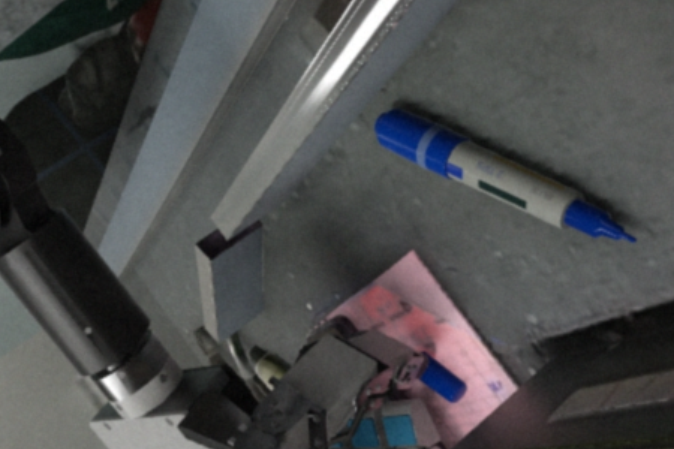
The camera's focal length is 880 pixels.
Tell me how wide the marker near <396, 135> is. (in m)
0.017 metres.

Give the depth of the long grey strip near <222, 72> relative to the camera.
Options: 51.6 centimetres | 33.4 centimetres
51.6 centimetres

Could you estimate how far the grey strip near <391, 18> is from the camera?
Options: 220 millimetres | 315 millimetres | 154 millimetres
315 millimetres

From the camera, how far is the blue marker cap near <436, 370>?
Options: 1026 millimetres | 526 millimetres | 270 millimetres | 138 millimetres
526 millimetres

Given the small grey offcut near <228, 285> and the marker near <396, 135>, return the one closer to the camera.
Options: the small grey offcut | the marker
the marker

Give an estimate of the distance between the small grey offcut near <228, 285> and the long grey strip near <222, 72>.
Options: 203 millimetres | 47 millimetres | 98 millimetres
203 millimetres

